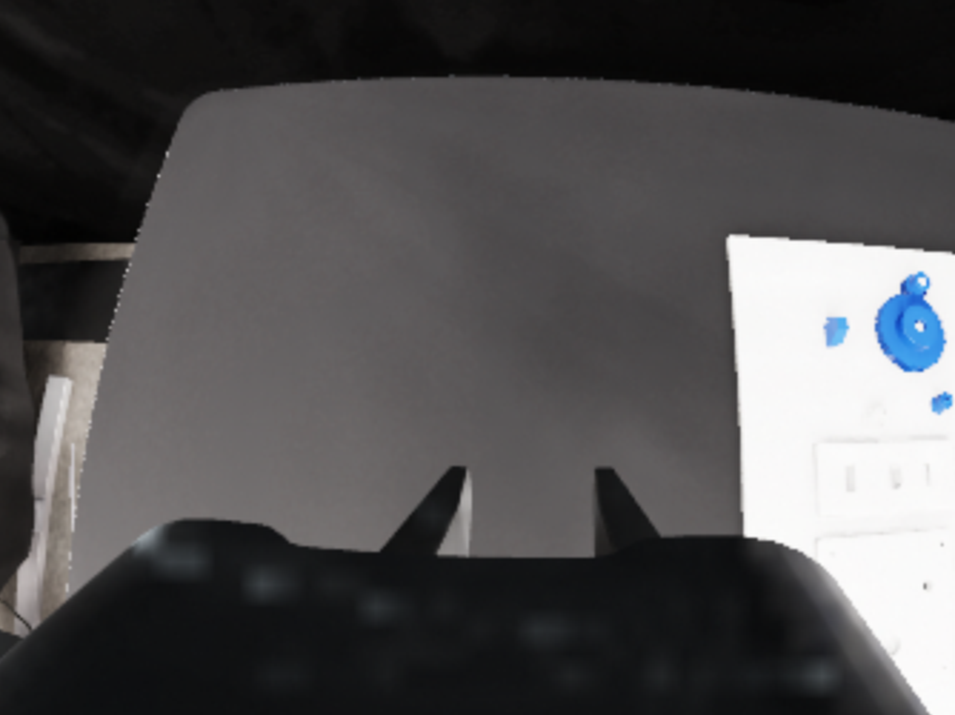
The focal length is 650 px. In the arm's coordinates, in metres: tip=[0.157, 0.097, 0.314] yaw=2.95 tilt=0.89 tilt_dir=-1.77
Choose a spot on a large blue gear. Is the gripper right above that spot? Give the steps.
Large blue gear: pixel (896, 327)
Spot straight below the gripper: (541, 538)
Error right in the image ≈ 0.264 m
Error up in the image ≈ 0.142 m
Image right, in the arm's axes = (cos(yaw), sin(yaw)) = (cos(2.95), sin(2.95)) = (-0.982, 0.190)
Image up, in the arm's axes = (-sin(yaw), cos(yaw)) = (-0.190, -0.982)
Move = error right · image right + error up · image up = 0.264 · (-0.982, 0.190) + 0.142 · (-0.190, -0.982) = (-0.286, -0.089) m
Goal = tip + move = (0.157, 0.097) + (-0.286, -0.089) = (-0.129, 0.008) m
Length of the move = √((-0.286)² + (-0.089)²) = 0.300 m
Lined up (within 0.02 m)? 0.300 ≥ 0.02, so no
